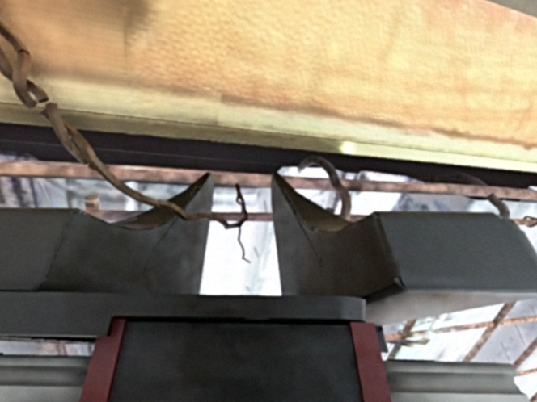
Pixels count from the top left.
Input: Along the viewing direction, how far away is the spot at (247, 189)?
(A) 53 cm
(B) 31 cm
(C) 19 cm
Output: C
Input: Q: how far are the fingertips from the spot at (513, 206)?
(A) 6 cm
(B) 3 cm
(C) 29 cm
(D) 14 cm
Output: C
